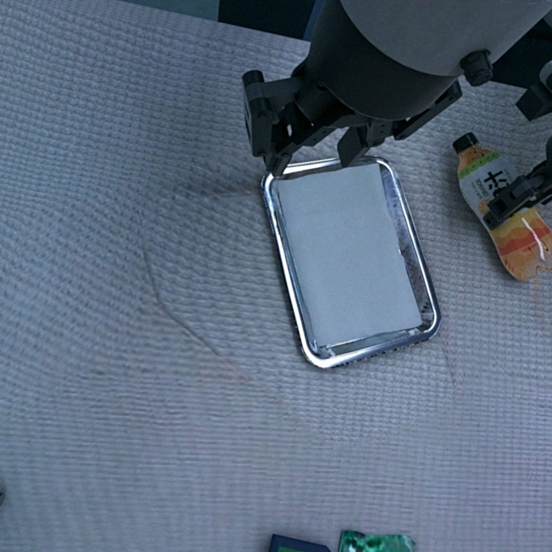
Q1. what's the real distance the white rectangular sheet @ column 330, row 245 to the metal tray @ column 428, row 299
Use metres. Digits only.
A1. 0.142

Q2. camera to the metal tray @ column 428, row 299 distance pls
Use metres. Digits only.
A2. 0.571

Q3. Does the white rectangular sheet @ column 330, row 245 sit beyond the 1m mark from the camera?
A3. no

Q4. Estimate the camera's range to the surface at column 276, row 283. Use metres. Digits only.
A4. 0.552

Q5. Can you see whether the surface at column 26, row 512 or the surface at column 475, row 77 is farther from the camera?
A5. surface at column 26, row 512

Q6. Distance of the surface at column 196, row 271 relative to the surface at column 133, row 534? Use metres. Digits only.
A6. 0.287

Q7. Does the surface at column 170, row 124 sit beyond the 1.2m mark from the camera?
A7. no

